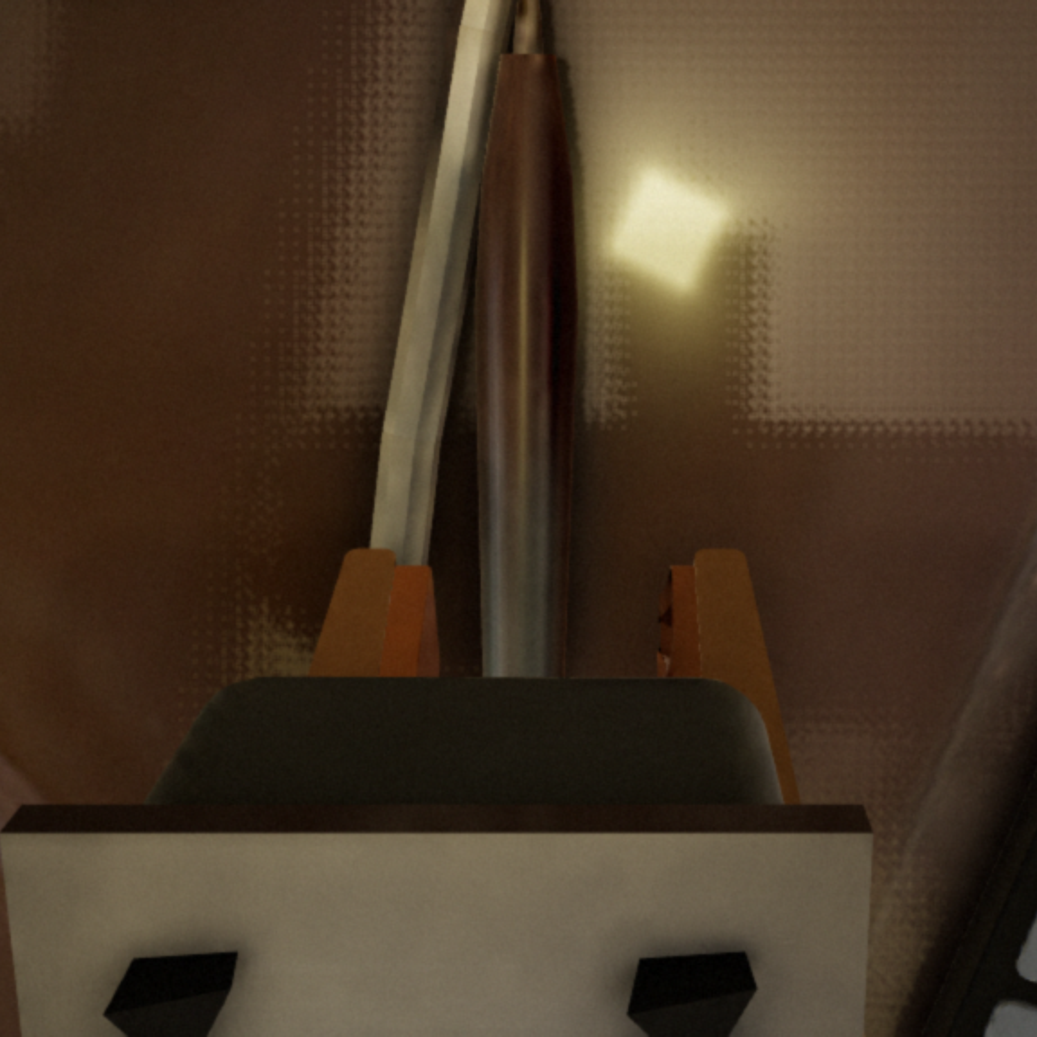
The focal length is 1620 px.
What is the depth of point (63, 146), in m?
0.172
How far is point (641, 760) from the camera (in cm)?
5.9
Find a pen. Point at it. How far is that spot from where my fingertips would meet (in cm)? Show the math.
Where the fingertips would meet: at (546, 612), depth ≈ 14.2 cm
Pen: at (513, 423), depth ≈ 16.4 cm
Forward = object depth − fingertip depth = 16.4 − 14.2 = 2.2 cm
Right of the fingertips ≈ -0.4 cm
Down from the fingertips ≈ -1.8 cm
Distance = √(forward² + right² + down²) = √(2.2² + (-0.4)² + (-1.8)²) = 2.9 cm
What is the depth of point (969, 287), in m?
0.168
